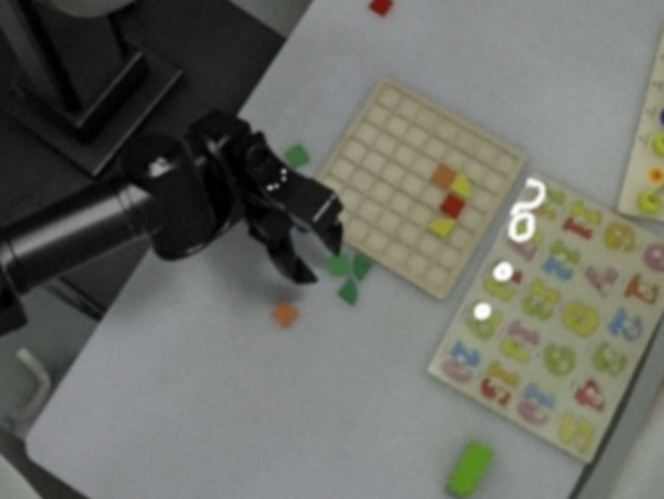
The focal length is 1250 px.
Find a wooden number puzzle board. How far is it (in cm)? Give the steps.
Pixel: (548, 271)
Edge pixels: (507, 419), (615, 214)
Apparent span = sqrt((615 - 507)^2 + (419 - 214)^2) = 232 px
True span: about 30.3 cm
Depth = focal length * true span / apparent span = 1250 * 30.3 / 232 = 163.3 cm
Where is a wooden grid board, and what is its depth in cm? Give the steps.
Pixel: (367, 184)
Edge pixels: (339, 143), (485, 229)
Apparent span = sqrt((485 - 339)^2 + (229 - 143)^2) = 169 px
True span: about 22.4 cm
Depth = focal length * true span / apparent span = 1250 * 22.4 / 169 = 165.7 cm
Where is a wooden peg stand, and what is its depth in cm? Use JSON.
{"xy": [648, 166], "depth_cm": 165.3}
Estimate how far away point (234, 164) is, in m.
1.343
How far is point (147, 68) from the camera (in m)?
2.158
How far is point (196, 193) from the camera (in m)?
1.322
